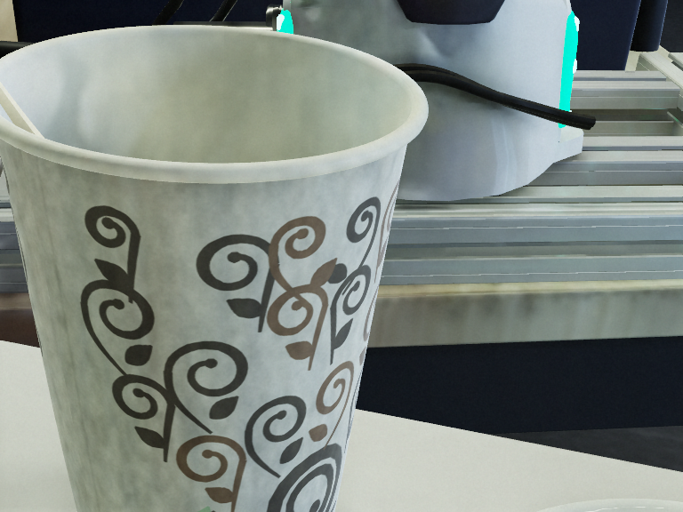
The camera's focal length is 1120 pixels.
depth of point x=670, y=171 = 621mm
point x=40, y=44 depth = 240mm
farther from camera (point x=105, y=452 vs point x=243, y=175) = point x=105, y=452
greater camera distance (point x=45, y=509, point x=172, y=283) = point x=45, y=509
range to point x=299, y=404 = 223mm
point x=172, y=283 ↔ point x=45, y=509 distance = 108mm
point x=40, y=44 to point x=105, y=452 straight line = 88mm
